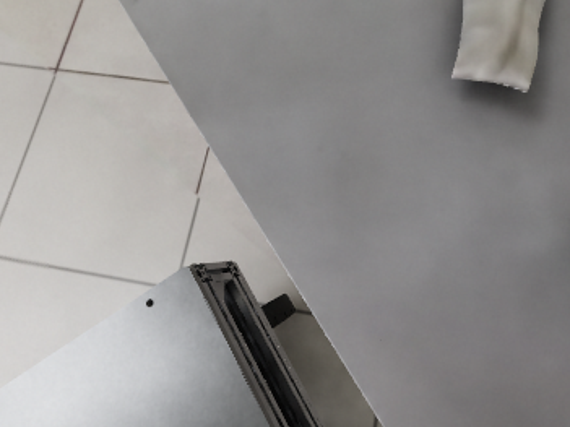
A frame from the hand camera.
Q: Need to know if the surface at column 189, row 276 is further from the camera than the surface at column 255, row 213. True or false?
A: true
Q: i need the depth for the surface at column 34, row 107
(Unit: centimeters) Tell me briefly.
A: I'd estimate 114.0 cm.
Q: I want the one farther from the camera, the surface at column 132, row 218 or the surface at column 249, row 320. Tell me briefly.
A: I'd go with the surface at column 132, row 218.
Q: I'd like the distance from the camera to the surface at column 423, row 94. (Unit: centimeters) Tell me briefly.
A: 11.5 cm or so.
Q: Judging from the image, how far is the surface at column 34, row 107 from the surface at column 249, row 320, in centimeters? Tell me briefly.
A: 96.2 cm or so.
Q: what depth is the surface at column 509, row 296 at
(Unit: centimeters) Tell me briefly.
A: The depth is 10.1 cm.
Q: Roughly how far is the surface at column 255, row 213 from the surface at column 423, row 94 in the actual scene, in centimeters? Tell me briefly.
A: The distance is about 7.4 cm.
